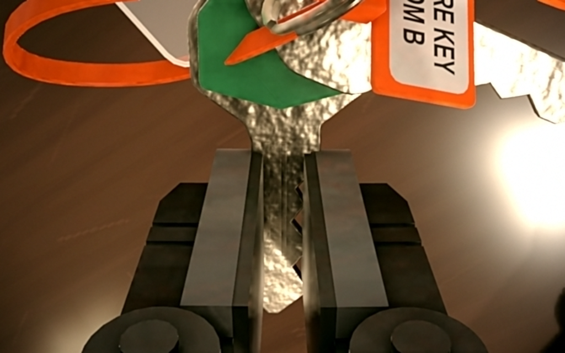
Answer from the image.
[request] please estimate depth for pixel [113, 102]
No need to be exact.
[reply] roughly 24 cm
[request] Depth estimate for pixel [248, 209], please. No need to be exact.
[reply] roughly 8 cm
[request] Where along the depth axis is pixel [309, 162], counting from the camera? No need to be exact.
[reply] roughly 9 cm
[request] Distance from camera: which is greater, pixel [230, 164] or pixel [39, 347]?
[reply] pixel [39, 347]
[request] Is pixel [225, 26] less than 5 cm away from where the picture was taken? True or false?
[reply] false
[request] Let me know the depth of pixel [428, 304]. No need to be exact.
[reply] roughly 7 cm
